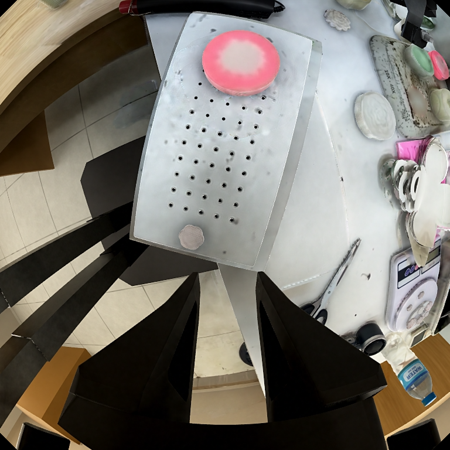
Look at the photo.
Query: How far do the arm's fingertips sit from the small flower-shaped disc at (190, 232)?
Result: 3.9 cm.
Query: What's nearer the fingertips, the off-white round disc at (371, 115) or the spot at (255, 171)?
Result: The closer one is the spot at (255, 171).
Query: Work out how far left or right the spot at (375, 78) is from the claw.
Result: Probably 23.5 cm to the right.
